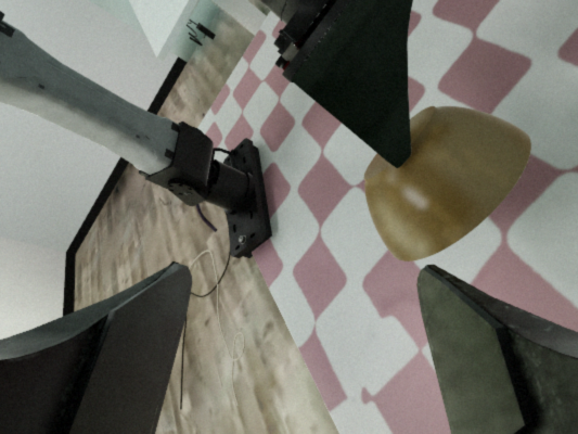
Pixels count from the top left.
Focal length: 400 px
* **the brown bowl located at (x=467, y=189) or the surface at (x=93, y=127) farther away:** The surface at (x=93, y=127)
* **lens-to-surface at (x=428, y=160) distance:** 22.7 cm
* **deeper of the surface at (x=368, y=89) and the surface at (x=137, y=347):** The surface at (x=368, y=89)
